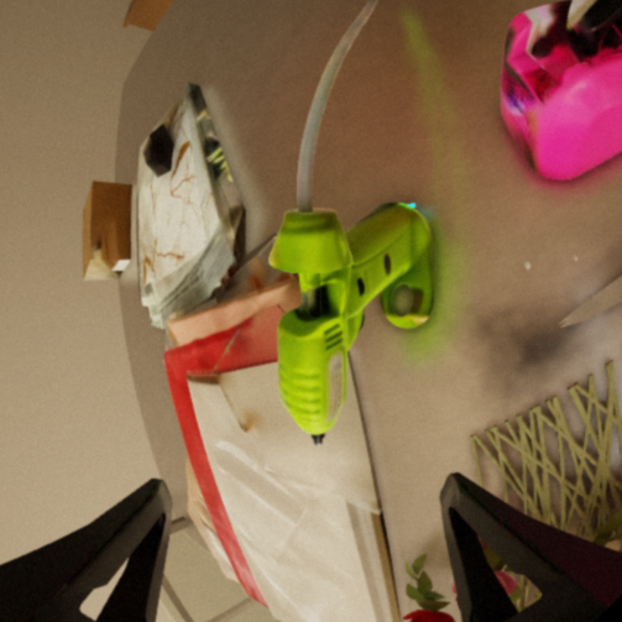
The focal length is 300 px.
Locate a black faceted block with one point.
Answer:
(162, 141)

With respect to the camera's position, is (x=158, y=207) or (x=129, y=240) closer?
(x=158, y=207)

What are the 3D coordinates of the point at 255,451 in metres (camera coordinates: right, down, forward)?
(-0.073, 0.190, 0.376)

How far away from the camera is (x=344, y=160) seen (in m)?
0.268

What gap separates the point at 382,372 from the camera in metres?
0.266

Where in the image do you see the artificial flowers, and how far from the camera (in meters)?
(600, 443), 0.138 meters

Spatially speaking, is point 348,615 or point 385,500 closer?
point 385,500

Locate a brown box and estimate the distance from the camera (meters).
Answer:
(103, 213), 0.622 meters

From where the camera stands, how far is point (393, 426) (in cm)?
26.1

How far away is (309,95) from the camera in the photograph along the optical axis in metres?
0.283

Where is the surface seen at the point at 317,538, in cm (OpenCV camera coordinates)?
(1.1, 29.8, 32.3)

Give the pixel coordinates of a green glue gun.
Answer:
(323, 325)

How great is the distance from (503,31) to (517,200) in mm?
161

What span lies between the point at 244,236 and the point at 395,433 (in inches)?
11.18

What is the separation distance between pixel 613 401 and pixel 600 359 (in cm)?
3.4

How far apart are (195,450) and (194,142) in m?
0.534

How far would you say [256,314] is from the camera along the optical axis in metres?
0.360

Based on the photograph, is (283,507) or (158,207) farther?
(158,207)

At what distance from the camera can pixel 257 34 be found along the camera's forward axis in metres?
0.327

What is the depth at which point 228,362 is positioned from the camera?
40.9cm

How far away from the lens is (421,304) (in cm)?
23.0
